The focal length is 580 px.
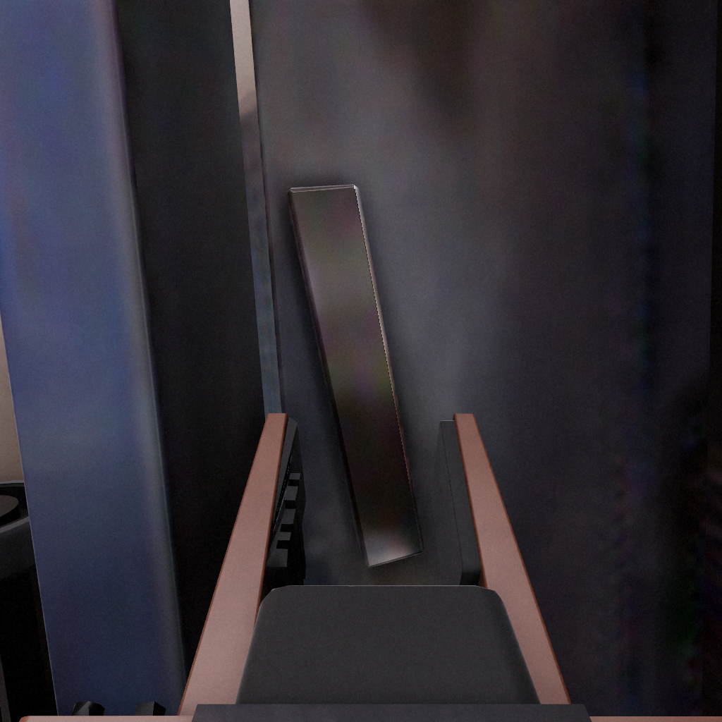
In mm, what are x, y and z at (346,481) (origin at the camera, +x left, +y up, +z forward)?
(4, -32, 150)

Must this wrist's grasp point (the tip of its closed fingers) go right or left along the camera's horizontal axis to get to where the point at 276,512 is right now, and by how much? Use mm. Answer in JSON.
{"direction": "left", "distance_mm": 17}

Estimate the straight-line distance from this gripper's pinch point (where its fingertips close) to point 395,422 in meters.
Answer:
0.019

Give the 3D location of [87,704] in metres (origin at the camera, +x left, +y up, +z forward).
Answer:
(0.035, -0.044, 0.074)

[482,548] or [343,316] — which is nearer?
[482,548]

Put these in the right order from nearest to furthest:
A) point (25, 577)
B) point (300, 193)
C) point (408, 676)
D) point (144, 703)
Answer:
point (408, 676) → point (144, 703) → point (300, 193) → point (25, 577)

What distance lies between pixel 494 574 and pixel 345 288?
0.246 ft

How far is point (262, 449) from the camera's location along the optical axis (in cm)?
11.4

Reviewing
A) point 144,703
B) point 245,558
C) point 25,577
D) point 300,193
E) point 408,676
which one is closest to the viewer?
point 408,676

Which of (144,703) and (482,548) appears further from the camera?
(482,548)

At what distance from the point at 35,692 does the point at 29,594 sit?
0.118 meters

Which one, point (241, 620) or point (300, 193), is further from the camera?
point (300, 193)

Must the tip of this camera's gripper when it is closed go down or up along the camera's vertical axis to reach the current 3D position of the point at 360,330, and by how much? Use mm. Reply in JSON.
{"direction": "up", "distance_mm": 30}

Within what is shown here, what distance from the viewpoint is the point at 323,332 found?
14.1 centimetres

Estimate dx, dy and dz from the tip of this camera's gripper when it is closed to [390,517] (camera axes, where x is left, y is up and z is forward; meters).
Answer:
(-0.006, -0.019, 0.019)

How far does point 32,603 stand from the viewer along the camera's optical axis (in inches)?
25.99

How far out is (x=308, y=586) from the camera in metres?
0.055

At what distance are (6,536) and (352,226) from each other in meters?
0.507

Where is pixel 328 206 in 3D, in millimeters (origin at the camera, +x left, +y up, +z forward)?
(8, 37, 138)

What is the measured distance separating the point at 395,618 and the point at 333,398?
9.4cm

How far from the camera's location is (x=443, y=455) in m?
0.116

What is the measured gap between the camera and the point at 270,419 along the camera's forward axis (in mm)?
121

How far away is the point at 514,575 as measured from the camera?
3.65 inches

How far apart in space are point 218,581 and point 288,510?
18mm

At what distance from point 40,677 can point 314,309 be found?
2.458 feet

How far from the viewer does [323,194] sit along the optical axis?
0.137 metres

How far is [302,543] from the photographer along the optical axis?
115 millimetres
